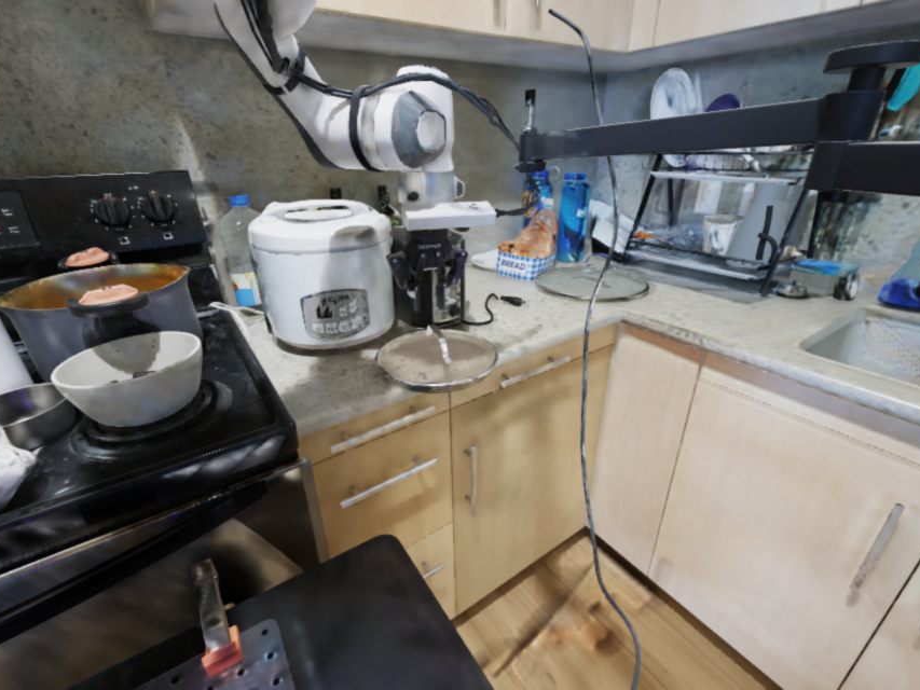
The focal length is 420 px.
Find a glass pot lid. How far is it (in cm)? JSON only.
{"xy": [431, 352], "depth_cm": 76.2}
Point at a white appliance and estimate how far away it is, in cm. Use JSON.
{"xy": [335, 261], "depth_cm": 74.8}
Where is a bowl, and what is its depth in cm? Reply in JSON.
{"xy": [138, 397], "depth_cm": 49.4}
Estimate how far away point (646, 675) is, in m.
1.075
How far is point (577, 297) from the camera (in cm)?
108.1
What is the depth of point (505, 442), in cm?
99.7
